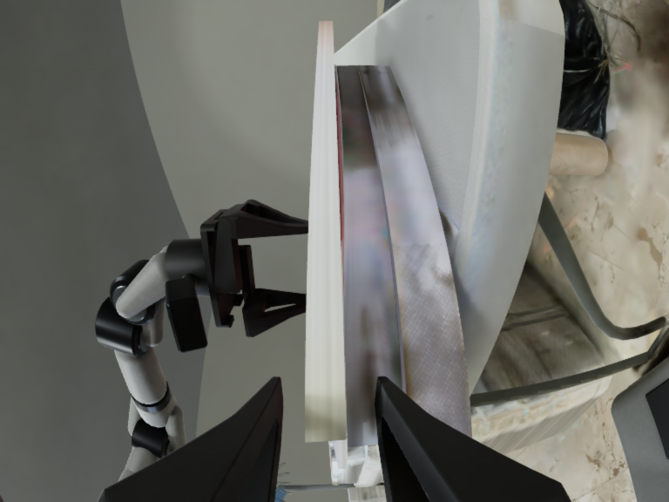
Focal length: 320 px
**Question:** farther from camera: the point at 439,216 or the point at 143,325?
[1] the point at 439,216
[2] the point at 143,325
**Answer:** [2]

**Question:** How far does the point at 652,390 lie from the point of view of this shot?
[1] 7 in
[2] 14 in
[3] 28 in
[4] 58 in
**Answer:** [2]

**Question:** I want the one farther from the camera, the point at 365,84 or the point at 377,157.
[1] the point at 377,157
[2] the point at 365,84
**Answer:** [2]

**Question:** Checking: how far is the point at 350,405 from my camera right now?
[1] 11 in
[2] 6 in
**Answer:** [2]

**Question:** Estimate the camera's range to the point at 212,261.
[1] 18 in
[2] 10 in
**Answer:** [2]

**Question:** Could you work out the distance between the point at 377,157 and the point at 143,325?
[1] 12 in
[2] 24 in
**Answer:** [1]

